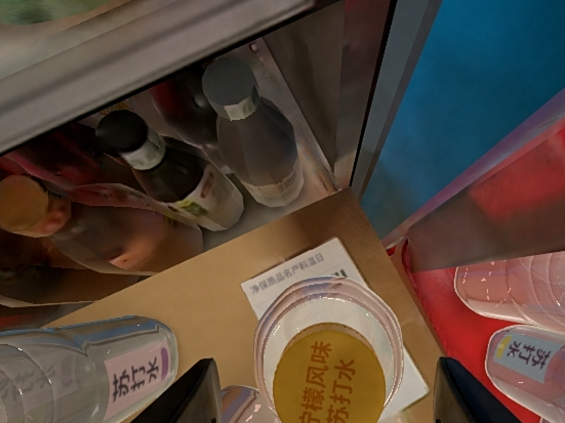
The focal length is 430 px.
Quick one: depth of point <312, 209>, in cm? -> 31.9 cm
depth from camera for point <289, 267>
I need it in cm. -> 31.4 cm
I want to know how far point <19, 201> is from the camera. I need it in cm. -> 25.4 cm
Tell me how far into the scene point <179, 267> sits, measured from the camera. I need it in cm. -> 32.2 cm
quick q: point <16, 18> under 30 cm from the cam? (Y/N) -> Y
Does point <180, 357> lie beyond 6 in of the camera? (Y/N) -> Y
